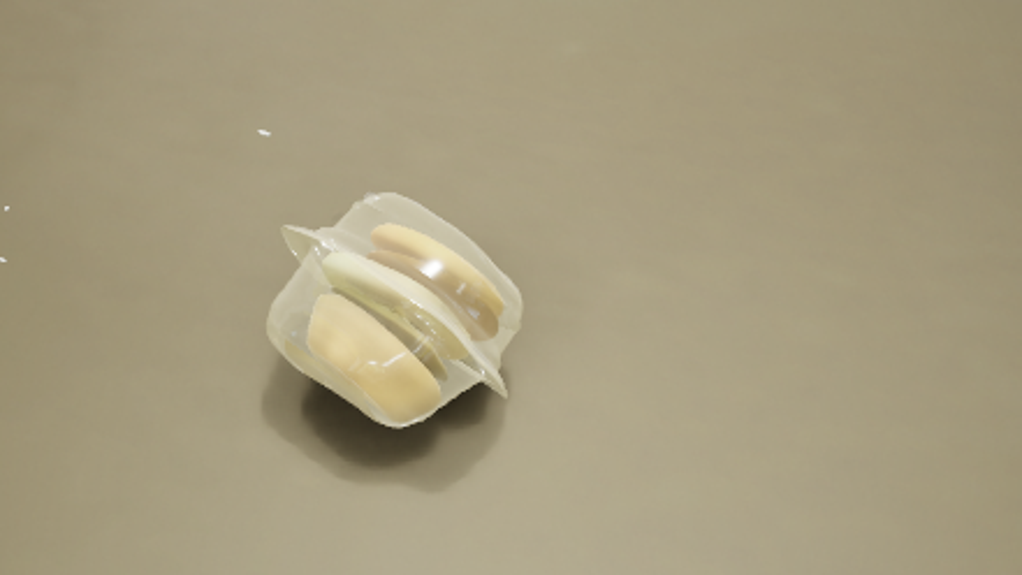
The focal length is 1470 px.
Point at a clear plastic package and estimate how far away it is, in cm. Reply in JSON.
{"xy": [429, 309], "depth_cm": 21.1}
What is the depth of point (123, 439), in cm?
23.3
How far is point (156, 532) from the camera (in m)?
0.219
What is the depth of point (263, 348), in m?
0.249
